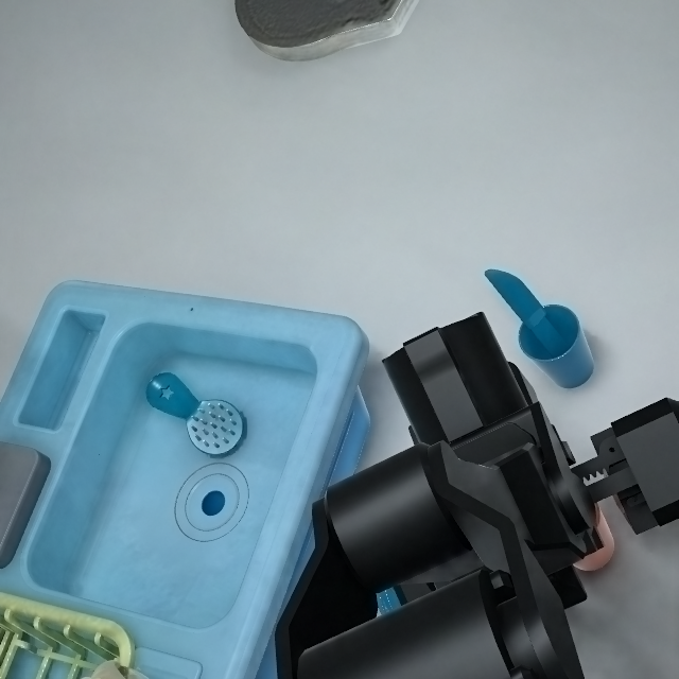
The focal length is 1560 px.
How far off is the blue knife @ (536, 317) from whoever took this picture, in centimeters? Use a full sentence. Answer: The z-distance from the camera to the blue knife @ (536, 317) is 101.7 cm.
Work out how far the blue utensil @ (207, 419) is from the camera's viewpoint. Give it in centimeters. Use a full sentence. Answer: The distance from the camera to the blue utensil @ (207, 419) is 108.3 cm.
I need to know which is nearer the camera, the point at (210, 237) or the yellow green dish basket @ (11, 603). Use a full sentence. Answer: Comparing the point at (210, 237) and the yellow green dish basket @ (11, 603), the smaller distance from the camera belongs to the yellow green dish basket @ (11, 603).
Say whether the point at (593, 91) is located less than 200 cm from the camera that shot this. Yes or no? Answer: yes
Estimate the distance from the camera to the point at (176, 441). Give it in centimeters. Use a full sentence. Answer: The point at (176, 441) sits 110.7 cm from the camera.
please estimate depth for the point at (638, 142)
Give it in centimeters. Use a full sentence. Answer: Seen from the camera, the point at (638, 142) lies at a depth of 111.1 cm.
What's the distance from my viewpoint to the point at (413, 158), in centimeters? Use a full sentence. Answer: The z-distance from the camera to the point at (413, 158) is 118.7 cm.
